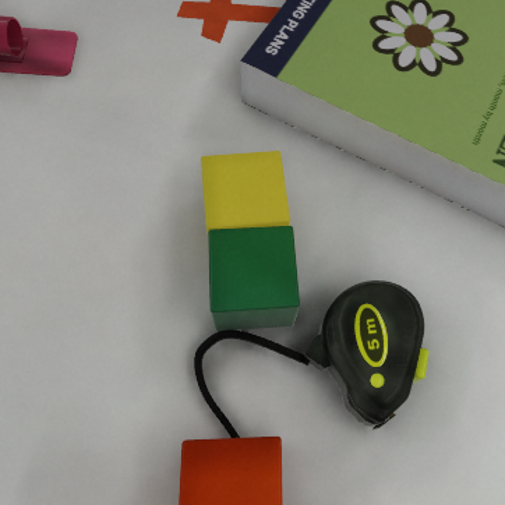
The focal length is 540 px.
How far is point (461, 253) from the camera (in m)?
0.380
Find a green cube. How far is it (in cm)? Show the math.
Pixel: (254, 254)
Endpoints: (209, 280), (297, 276)
Apparent span = sqrt((297 - 209)^2 + (280 - 276)^2) = 88 px
Real span ≈ 4.9 cm
Distance = focal length * real span / apparent span = 540 * 4.9 / 88 = 30.1 cm
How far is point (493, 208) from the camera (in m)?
0.378
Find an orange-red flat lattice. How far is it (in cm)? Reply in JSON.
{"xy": [212, 17], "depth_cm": 43.9}
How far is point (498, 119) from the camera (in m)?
0.372
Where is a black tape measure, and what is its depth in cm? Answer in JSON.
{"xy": [362, 328], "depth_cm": 31.2}
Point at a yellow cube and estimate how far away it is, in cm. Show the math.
Pixel: (240, 182)
Endpoints: (203, 194), (285, 187)
Apparent span = sqrt((285 - 203)^2 + (194 - 187)^2) = 82 px
Real span ≈ 4.9 cm
Distance = focal length * real span / apparent span = 540 * 4.9 / 82 = 32.3 cm
